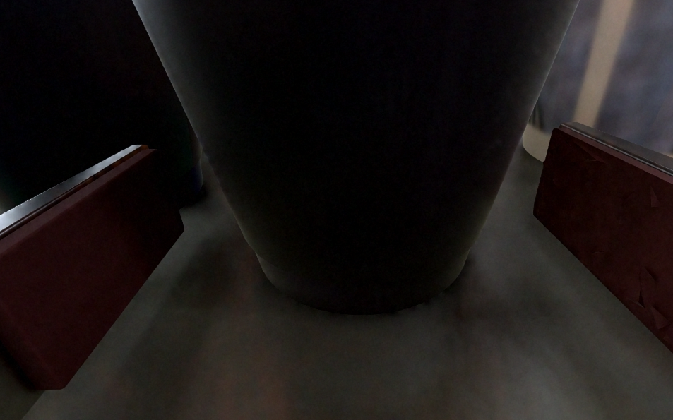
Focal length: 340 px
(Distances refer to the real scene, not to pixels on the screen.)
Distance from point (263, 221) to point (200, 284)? 0.035 m
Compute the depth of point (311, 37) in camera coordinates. 0.036 m
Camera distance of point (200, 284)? 0.084 m
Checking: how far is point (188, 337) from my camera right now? 0.071 m
